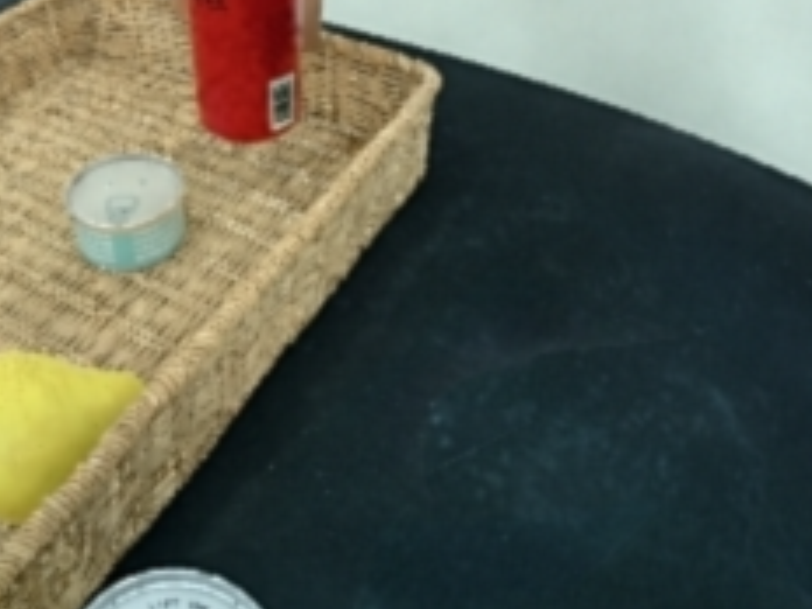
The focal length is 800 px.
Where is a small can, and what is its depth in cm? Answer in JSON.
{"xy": [131, 239], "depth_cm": 37.9}
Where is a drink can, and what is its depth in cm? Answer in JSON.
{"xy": [257, 96], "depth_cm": 37.2}
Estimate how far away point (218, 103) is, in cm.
37.6
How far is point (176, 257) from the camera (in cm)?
40.7
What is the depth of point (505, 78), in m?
0.554
